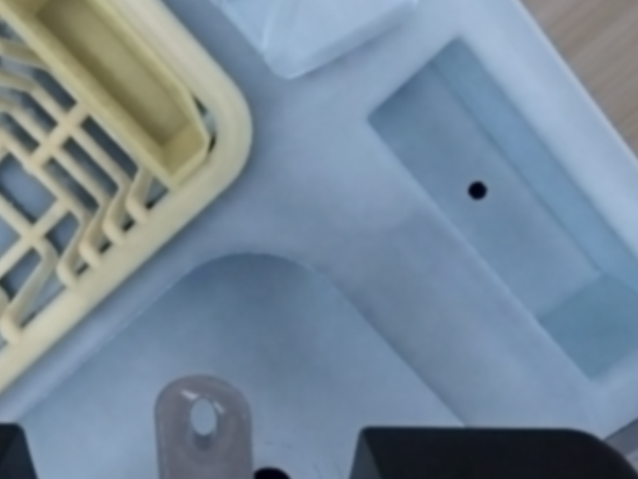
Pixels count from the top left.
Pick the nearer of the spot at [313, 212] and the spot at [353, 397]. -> spot at [313, 212]
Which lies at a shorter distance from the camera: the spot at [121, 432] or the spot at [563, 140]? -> spot at [563, 140]
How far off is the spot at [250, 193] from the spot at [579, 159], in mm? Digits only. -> 76
